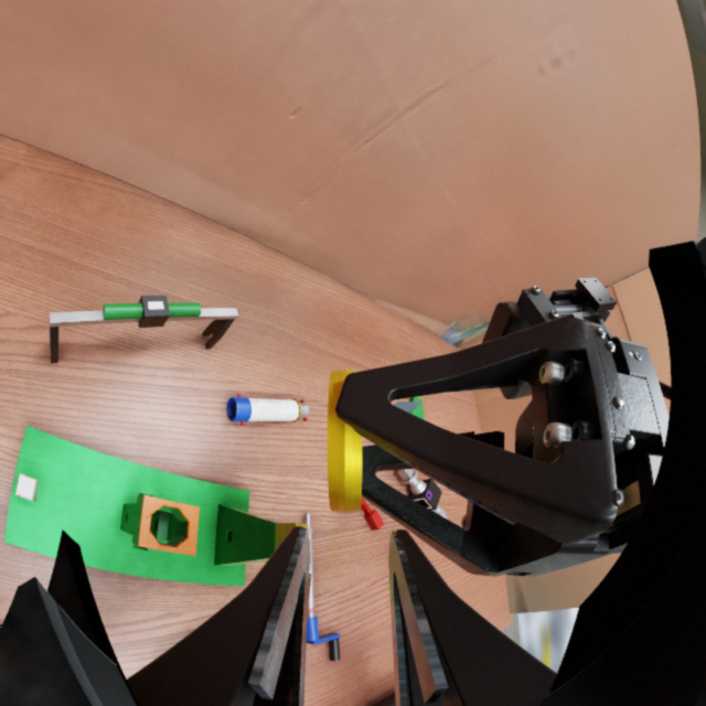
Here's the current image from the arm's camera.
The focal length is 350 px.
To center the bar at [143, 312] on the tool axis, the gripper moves 18.8 centimetres to the left and 2.7 centimetres up.
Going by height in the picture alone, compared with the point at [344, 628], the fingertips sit higher.
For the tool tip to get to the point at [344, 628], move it 1.1 centimetres to the left, 40.2 centimetres down and 15.5 centimetres forward.
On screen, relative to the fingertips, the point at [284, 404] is higher.
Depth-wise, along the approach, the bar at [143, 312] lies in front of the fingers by 20.1 centimetres.
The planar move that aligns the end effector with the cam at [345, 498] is 0.1 centimetres to the left and 1.1 centimetres up.
